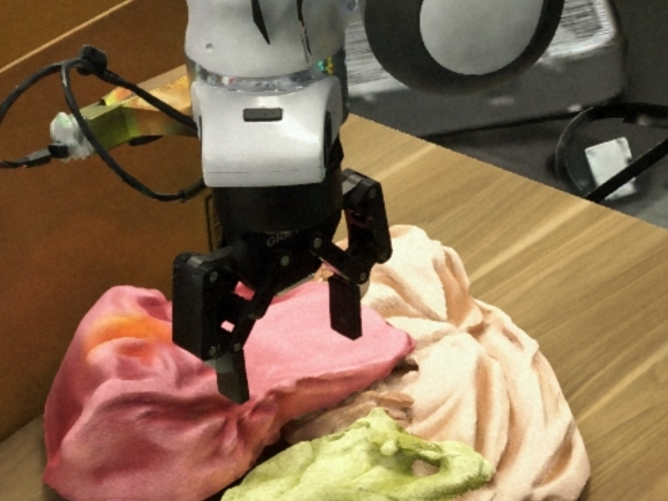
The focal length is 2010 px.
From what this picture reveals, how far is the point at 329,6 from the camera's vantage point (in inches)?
42.32

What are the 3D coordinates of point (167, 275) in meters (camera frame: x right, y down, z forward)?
(-0.123, 0.019, 1.492)

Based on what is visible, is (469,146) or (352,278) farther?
(469,146)

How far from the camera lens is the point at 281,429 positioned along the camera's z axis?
1.356 meters

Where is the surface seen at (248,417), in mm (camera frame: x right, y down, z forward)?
(-55, 107, 1286)

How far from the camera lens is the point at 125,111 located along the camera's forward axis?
1139 millimetres

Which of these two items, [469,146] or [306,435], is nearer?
[306,435]

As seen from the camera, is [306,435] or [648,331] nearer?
[306,435]

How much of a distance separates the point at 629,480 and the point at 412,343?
173mm

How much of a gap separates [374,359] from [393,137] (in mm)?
434

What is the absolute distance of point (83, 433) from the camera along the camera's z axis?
1.235 m

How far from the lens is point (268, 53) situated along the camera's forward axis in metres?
1.061

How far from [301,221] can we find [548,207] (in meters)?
0.542

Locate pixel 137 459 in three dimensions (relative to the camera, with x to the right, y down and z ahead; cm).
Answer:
(-12.2, 13.0, 125.2)

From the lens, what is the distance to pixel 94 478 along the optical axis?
1267 mm

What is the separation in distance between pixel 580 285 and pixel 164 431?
0.416m

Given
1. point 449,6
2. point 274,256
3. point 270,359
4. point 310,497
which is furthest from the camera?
point 270,359

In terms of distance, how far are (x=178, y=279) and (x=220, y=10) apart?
0.165 meters

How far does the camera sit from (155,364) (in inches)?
49.57

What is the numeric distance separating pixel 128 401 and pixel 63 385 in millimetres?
111

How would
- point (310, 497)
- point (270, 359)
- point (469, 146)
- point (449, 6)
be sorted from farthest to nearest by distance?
point (469, 146), point (270, 359), point (310, 497), point (449, 6)

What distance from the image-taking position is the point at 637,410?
1386 millimetres

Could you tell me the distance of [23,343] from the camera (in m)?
1.379
